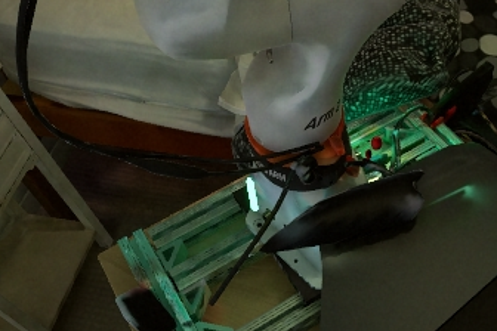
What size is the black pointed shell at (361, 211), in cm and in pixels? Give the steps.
True size ≈ 15.9 cm
Edge pixels: (269, 238), (421, 195)
Size in pixels = √((421 − 269)² + (238 − 195)²) = 158 px
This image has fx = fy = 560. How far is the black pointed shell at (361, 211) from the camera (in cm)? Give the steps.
Distance from the camera = focal length × true size / size in pixels = 560 × 15.9 / 158 = 56.4 cm
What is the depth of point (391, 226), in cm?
55.8
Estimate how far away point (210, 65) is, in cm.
107.3
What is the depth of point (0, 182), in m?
1.20
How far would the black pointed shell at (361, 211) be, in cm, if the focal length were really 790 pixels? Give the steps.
Distance from the camera = focal length × true size / size in pixels = 790 × 15.9 / 158 = 79.5 cm
